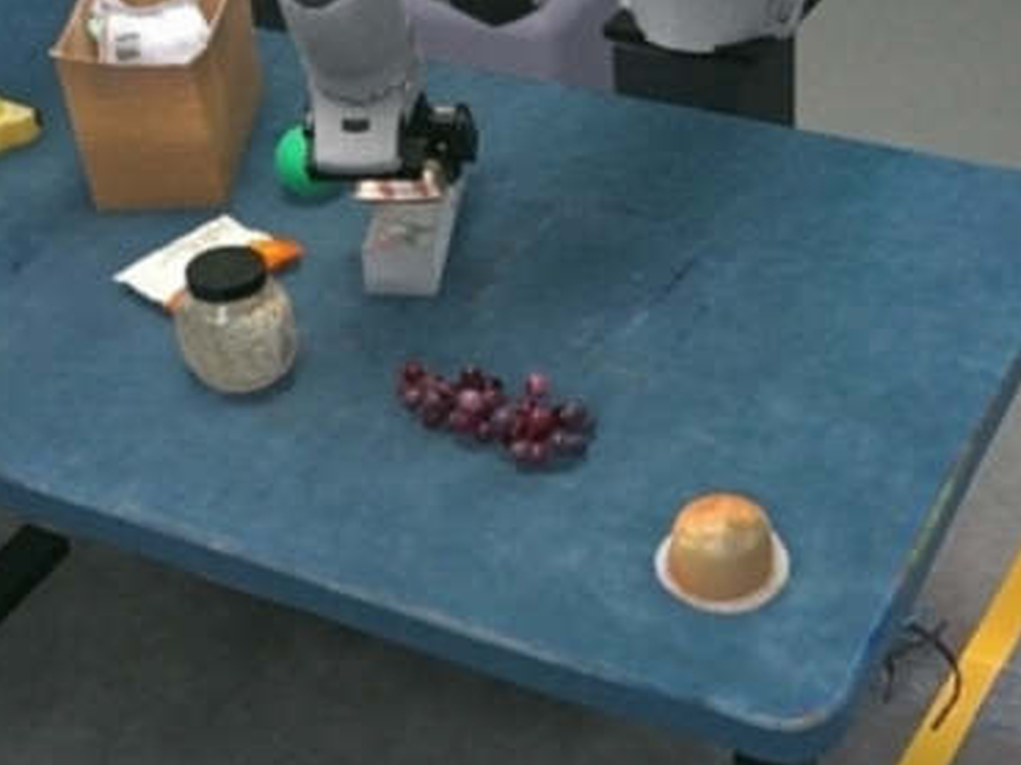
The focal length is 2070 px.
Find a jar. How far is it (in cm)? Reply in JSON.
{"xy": [260, 349], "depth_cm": 161.6}
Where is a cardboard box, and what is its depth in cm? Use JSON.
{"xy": [155, 131], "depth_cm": 184.7}
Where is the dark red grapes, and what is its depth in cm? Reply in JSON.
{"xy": [531, 429], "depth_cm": 153.7}
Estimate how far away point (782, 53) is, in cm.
213.1
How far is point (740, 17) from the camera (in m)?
2.05
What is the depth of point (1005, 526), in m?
2.56
